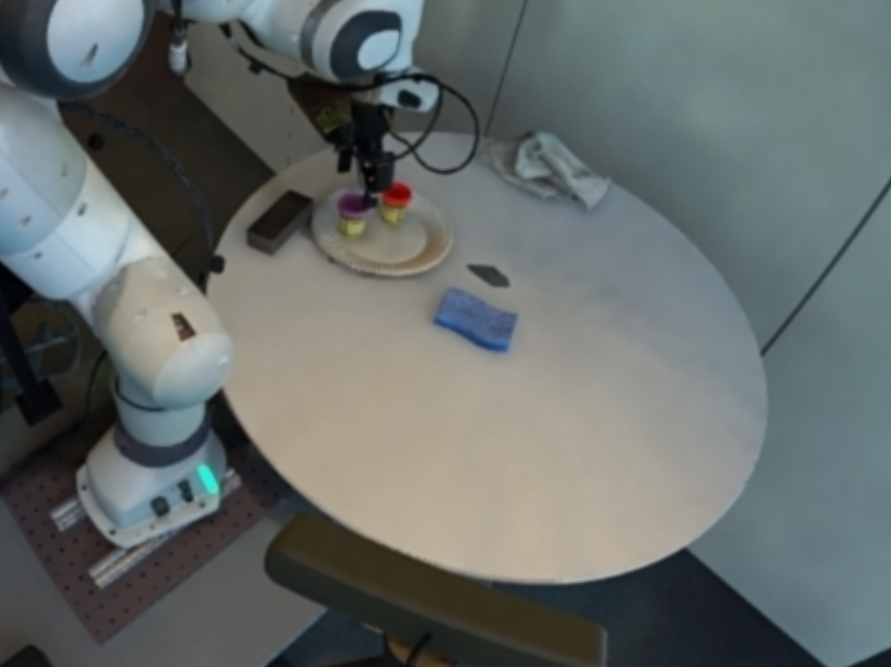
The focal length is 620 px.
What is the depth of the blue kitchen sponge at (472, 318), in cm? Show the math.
Physical size ≈ 10.8 cm
Endpoints: (440, 305), (511, 335)
Size in the image = sqrt((511 - 440)^2 + (335 - 305)^2) = 77 px
Depth = focal length * physical size / size in the image = 620 * 10.8 / 77 = 87.0 cm
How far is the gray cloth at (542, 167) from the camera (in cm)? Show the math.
Physical size ≈ 22.1 cm
Endpoints: (505, 139), (591, 205)
Size in the image = sqrt((591 - 505)^2 + (205 - 139)^2) = 108 px
Depth = focal length * physical size / size in the image = 620 * 22.1 / 108 = 126.9 cm
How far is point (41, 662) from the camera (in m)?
0.531
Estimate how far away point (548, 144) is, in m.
1.168
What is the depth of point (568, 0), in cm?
142.1
